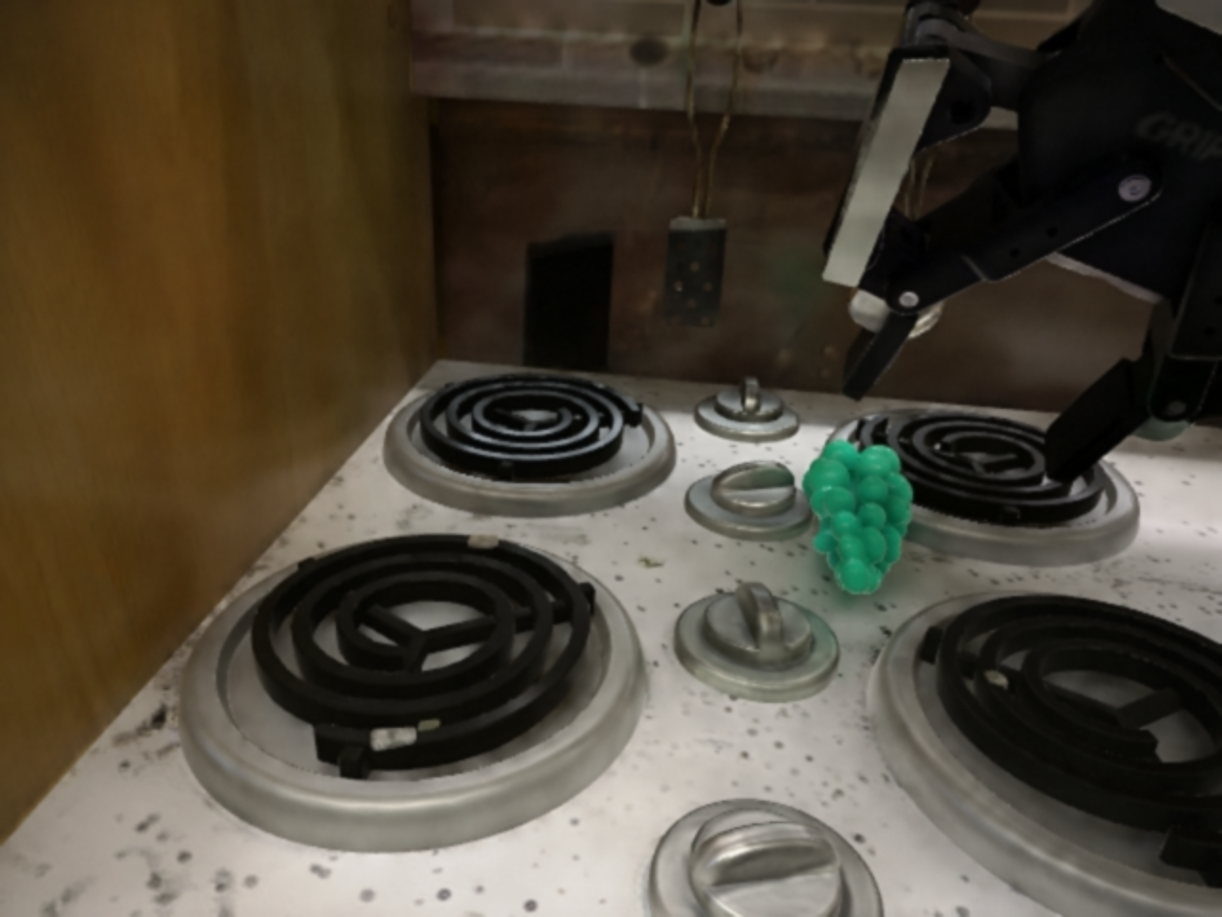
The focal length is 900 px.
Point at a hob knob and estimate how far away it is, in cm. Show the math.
Pixel: (741, 629)
Edge pixels: (716, 600), (797, 658)
Size in the image = sqrt((797 - 716)^2 + (658 - 600)^2) = 100 px
Actual size ≈ 3.3 cm
Distance from the camera = focal length * actual size / size in the image = 900 * 3.3 / 100 = 29.7 cm
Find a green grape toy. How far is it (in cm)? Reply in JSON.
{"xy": [873, 480], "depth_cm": 32.3}
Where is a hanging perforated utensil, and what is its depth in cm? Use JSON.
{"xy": [676, 266], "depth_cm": 42.4}
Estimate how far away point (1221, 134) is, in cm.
18.5
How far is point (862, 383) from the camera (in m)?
0.264
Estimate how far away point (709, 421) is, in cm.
45.0
